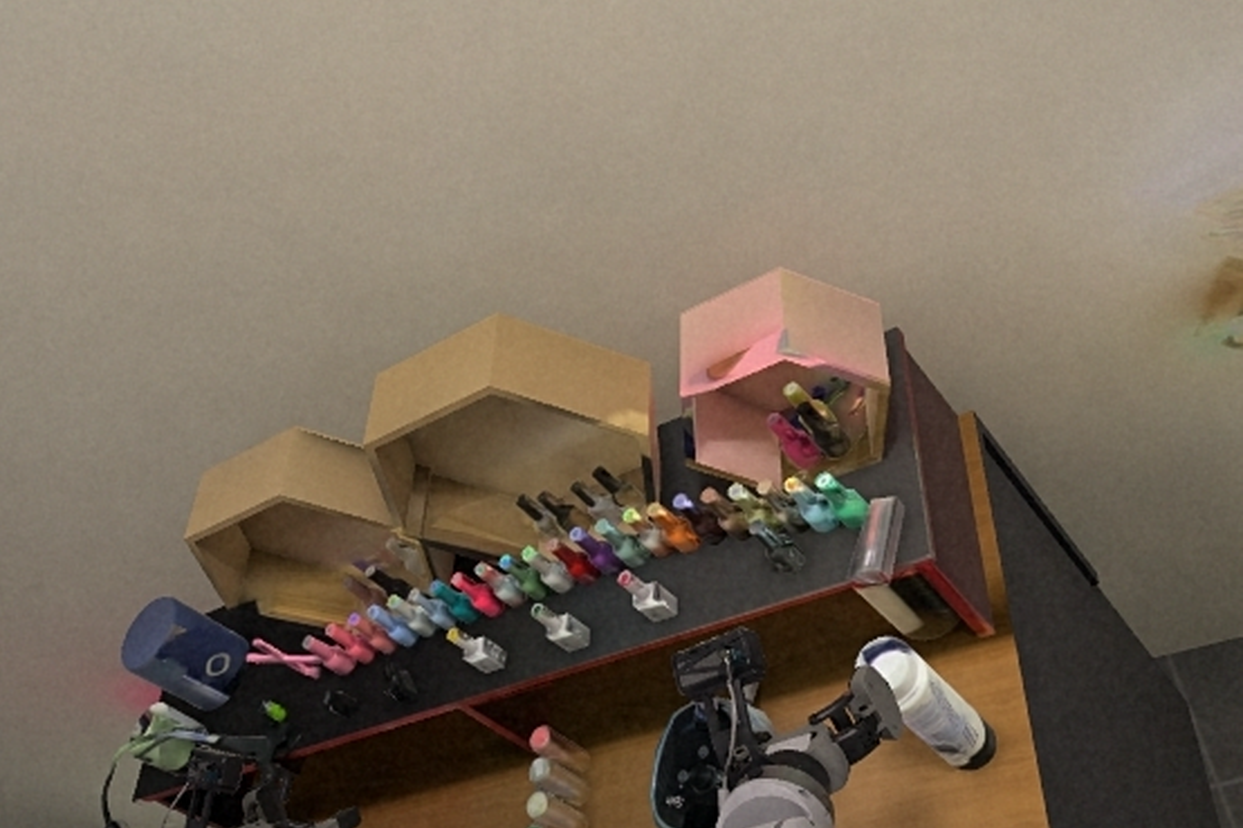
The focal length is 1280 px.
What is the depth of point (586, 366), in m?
1.310
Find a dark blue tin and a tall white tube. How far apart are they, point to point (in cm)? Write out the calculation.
Dark blue tin: at (180, 640), depth ≈ 172.9 cm
Tall white tube: at (936, 728), depth ≈ 116.5 cm
Offset across the image ≈ 84.1 cm
Depth offset = 172.9 - 116.5 = 56.4 cm
Straight-line distance = √(offset across the image² + depth offset²) = √(84.1² + 56.4²) = 101.3 cm
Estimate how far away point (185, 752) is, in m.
1.723
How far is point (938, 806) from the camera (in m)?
1.233
